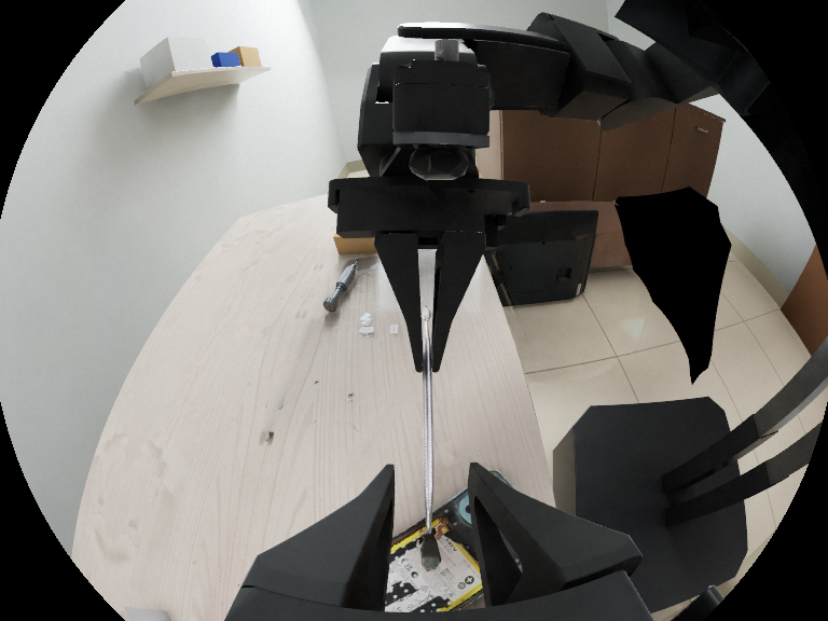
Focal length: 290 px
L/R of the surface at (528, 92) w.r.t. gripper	right
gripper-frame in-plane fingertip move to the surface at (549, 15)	right 0.125 m and up 0.343 m
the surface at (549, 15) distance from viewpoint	0.157 m
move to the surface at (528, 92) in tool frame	right 0.094 m, up 0.243 m and forward 0.129 m
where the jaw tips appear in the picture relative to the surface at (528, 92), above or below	below
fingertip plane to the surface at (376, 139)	0.049 m
